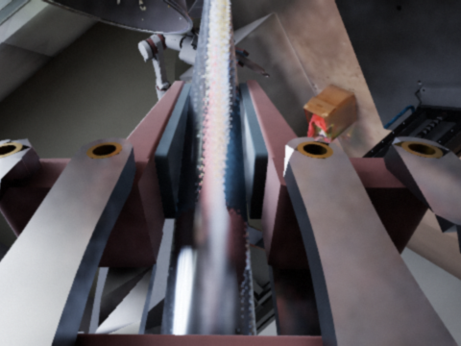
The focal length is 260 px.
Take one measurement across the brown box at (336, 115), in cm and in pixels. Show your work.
Real size: about 31.5 cm
Endpoints: (318, 94), (347, 128)
Size in pixels = sqrt((347 - 318)^2 + (128 - 94)^2) = 45 px
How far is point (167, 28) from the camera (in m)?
0.58
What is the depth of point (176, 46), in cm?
70.7
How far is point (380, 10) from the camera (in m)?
0.67
